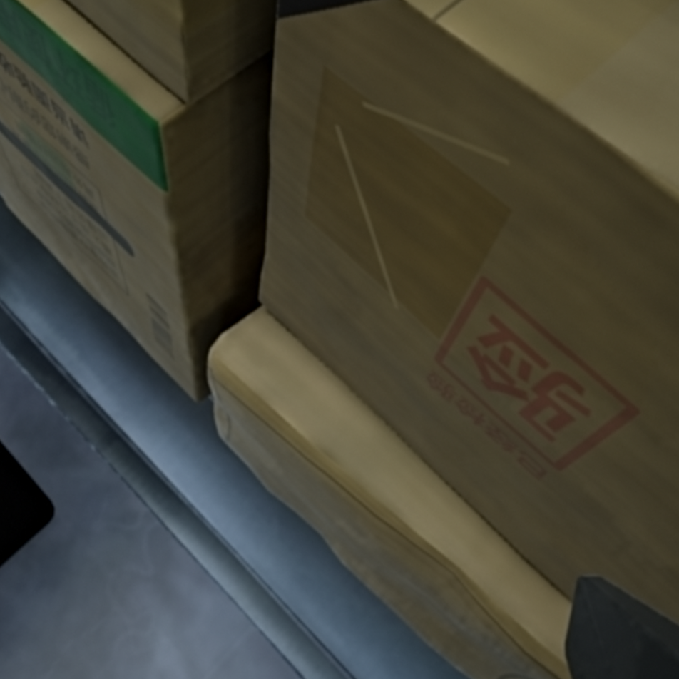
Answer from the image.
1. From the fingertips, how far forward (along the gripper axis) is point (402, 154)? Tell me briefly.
Around 0.051 metres forward.
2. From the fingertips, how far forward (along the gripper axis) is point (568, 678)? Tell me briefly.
Around 0.064 metres forward.
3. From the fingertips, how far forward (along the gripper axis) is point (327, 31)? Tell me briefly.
Around 0.054 metres forward.
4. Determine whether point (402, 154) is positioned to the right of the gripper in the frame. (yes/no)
yes
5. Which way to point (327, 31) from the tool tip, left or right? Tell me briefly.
right
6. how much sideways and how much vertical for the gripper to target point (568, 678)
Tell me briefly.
0.082 metres right and 0.083 metres down in the tool frame.
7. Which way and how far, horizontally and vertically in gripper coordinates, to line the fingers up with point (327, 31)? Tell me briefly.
Go 0.013 metres right and 0.075 metres up.
